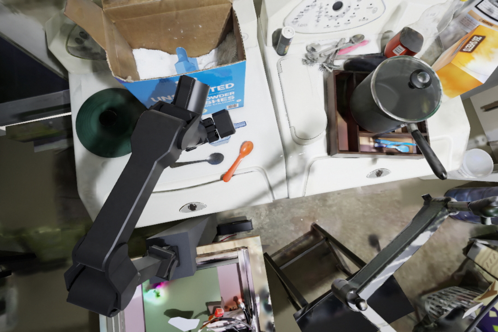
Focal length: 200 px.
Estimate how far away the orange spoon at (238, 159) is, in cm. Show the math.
True size ~ 16.2 cm
Endpoints: (224, 181), (251, 141)
Size in the image = sqrt((251 - 224)**2 + (181 - 141)**2) = 48 px
Depth = focal length * true size / size in the image = 200 * 16.2 / 48 = 67.5 cm
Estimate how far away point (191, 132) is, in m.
0.329
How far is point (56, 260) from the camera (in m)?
1.413
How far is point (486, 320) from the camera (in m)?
1.183
